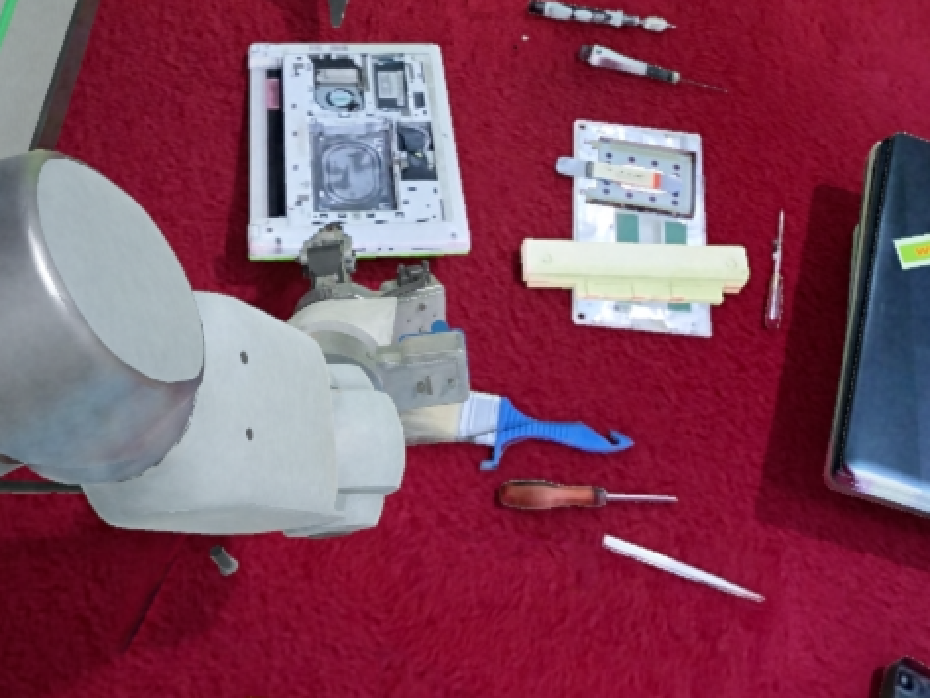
The real-world width of the pale yellow bar at (691, 268) is close to 5.1 centimeters.
The distance of the screwdriver at (508, 492) from the pale yellow bar at (691, 268) is about 26.5 centimeters.
End to end, the pale yellow bar at (691, 268) spans about 20.0 centimeters.
From the lens, the pale yellow bar at (691, 268) is about 106.3 centimeters away.
